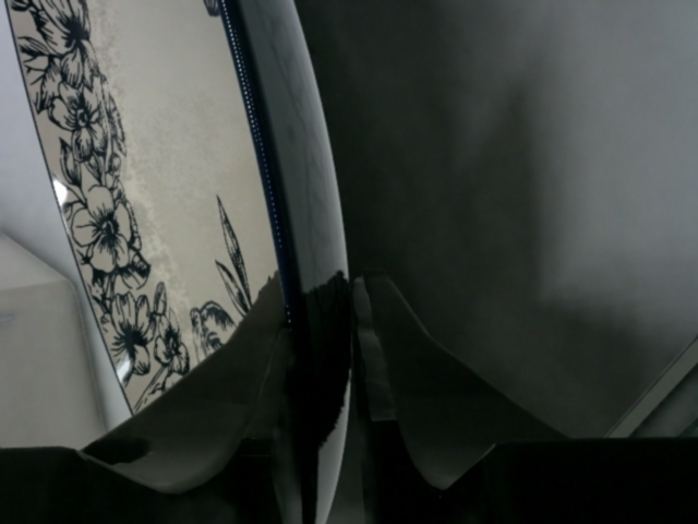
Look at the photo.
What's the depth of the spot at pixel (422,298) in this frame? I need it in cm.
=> 17.0 centimetres
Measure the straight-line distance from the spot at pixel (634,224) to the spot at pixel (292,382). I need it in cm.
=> 5.6 centimetres
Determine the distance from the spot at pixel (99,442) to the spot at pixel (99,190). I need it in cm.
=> 22.5 centimetres
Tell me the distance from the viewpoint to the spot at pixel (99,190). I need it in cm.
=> 28.9 centimetres
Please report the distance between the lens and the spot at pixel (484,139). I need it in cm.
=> 14.3 centimetres
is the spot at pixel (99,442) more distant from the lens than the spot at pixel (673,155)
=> no
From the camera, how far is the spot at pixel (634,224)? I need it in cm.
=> 12.2 centimetres
